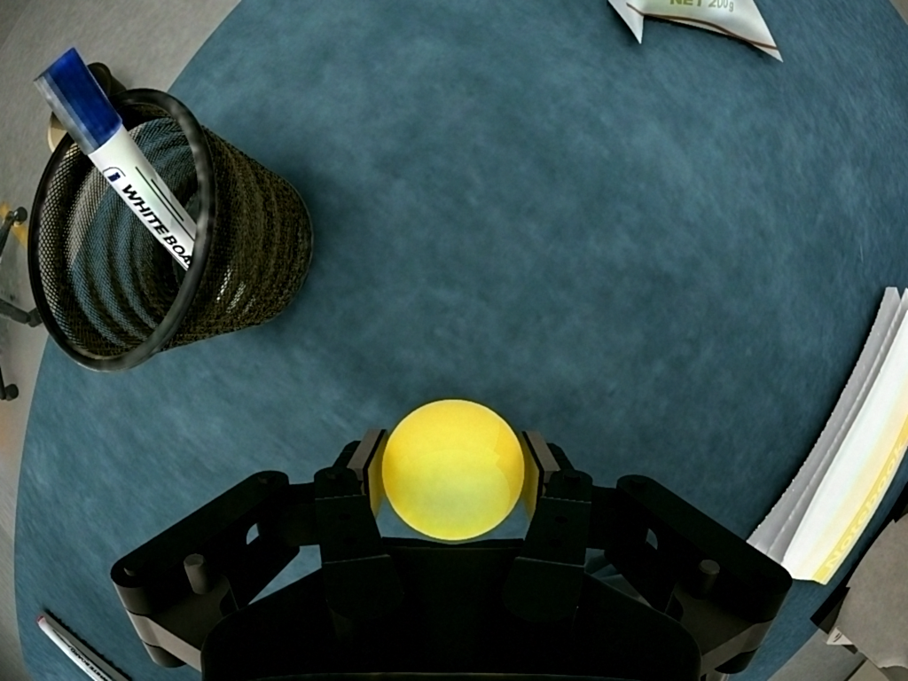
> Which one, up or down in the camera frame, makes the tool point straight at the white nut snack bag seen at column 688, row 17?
up
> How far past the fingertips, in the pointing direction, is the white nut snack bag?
4.6 centimetres
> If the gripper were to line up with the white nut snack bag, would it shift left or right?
right
